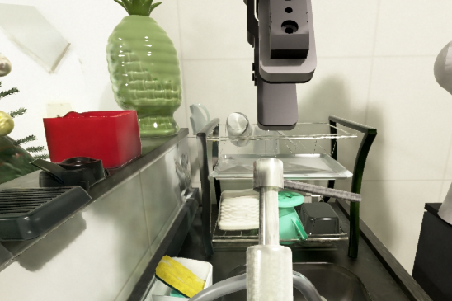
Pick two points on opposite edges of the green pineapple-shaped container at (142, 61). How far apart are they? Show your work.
Actual span ≈ 31.8 cm
Edge pixels: (137, 14), (152, 136)
Span in pixels = √((152 - 137)² + (136 - 14)²) = 123 px
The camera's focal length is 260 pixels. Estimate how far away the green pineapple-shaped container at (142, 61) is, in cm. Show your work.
Distance from the camera = focal length × actual span / span in pixels = 260 × 31.8 / 123 = 67.2 cm
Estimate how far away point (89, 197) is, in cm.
30.9
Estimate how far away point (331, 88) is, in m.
0.888
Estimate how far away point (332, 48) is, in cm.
85.2
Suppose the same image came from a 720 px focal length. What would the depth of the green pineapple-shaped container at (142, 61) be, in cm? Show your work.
Distance from the camera = focal length × actual span / span in pixels = 720 × 31.8 / 123 = 186.1 cm
